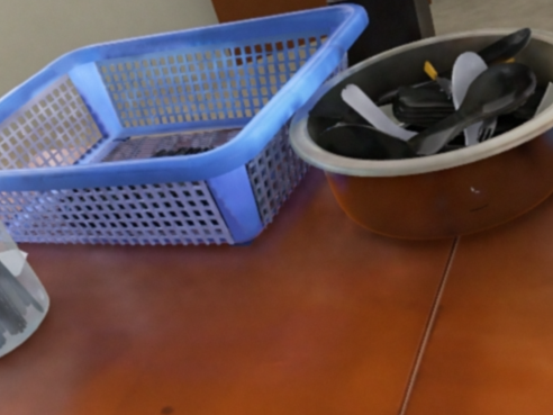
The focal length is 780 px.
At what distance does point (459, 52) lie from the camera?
31.09 inches

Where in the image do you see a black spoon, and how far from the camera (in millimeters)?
(496, 87), 695 millimeters

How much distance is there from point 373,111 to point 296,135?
72 millimetres

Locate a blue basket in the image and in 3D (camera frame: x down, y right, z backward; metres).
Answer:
(329, 57), at (-0.146, 0.052, -0.769)

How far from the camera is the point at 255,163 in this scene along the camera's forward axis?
70.3cm

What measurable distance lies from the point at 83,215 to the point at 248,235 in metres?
0.202

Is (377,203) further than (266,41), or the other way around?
(266,41)

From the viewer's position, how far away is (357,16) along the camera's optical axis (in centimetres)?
84.2

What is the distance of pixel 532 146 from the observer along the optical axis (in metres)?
0.616

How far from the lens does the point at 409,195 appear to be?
2.071ft

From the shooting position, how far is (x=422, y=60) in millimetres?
802

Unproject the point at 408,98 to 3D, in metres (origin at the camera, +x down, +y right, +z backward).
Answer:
(-0.095, 0.115, -0.684)

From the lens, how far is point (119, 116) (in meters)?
1.097

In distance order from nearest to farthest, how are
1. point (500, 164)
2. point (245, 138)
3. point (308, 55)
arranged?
point (500, 164), point (245, 138), point (308, 55)

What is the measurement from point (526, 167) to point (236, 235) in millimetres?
268

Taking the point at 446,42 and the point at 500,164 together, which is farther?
the point at 446,42

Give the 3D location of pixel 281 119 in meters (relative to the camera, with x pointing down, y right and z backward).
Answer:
(-0.077, 0.004, -0.693)

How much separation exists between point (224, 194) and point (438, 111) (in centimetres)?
20.3

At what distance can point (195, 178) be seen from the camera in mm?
652
